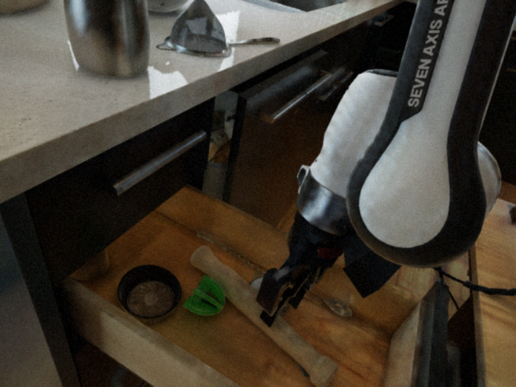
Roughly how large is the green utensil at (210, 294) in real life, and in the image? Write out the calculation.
True size ≈ 5.1 cm
Opposite edges: (198, 313), (218, 283)
Size in the image = sqrt((218 - 198)^2 + (313 - 283)^2) = 36 px
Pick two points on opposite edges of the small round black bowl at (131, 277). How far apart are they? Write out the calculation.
True size ≈ 9.2 cm
Opposite edges: (127, 271), (169, 313)
Size in the image = sqrt((169 - 127)^2 + (313 - 271)^2) = 59 px
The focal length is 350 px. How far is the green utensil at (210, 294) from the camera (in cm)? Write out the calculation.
Depth = focal length * true size / size in the image = 350 * 5.1 / 36 = 49.6 cm
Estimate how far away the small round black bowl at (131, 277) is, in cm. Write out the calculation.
Depth = focal length * true size / size in the image = 350 * 9.2 / 59 = 54.6 cm
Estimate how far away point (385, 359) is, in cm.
53.7
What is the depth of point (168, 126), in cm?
46.5
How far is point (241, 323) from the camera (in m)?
0.54
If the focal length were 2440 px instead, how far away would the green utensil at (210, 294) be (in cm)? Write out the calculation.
Depth = focal length * true size / size in the image = 2440 * 5.1 / 36 = 345.7 cm
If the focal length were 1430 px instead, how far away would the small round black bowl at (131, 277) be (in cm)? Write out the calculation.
Depth = focal length * true size / size in the image = 1430 * 9.2 / 59 = 223.0 cm
